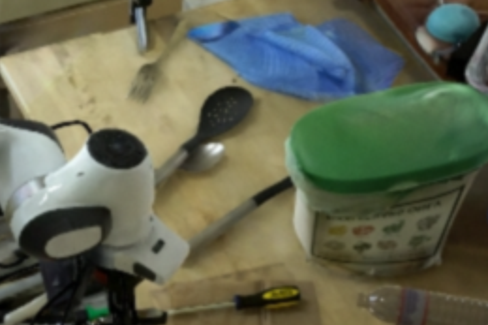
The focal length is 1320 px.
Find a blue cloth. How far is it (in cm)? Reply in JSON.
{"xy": [344, 62], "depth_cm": 222.4}
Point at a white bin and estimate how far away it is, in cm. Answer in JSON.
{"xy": [357, 149], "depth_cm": 178.1}
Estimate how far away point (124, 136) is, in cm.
151.3
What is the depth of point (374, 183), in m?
1.776
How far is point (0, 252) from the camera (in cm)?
217.5
